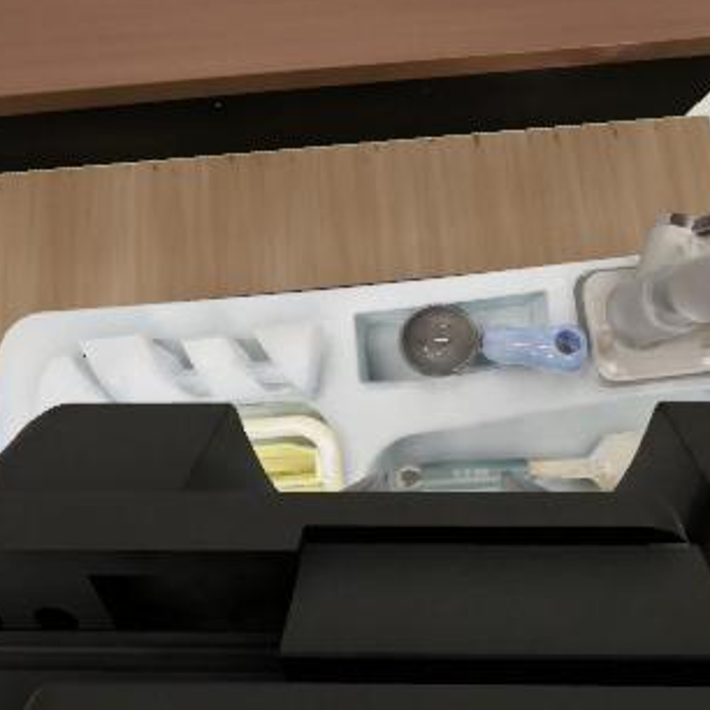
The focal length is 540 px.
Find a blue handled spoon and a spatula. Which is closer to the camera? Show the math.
Blue handled spoon: at (439, 349), depth: about 26.6 cm
Spatula: at (606, 467), depth: about 29.8 cm
Compare the depths: 26.6 < 29.8
Answer: blue handled spoon
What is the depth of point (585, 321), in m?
0.25
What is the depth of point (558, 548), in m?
0.04
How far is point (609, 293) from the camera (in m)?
0.26
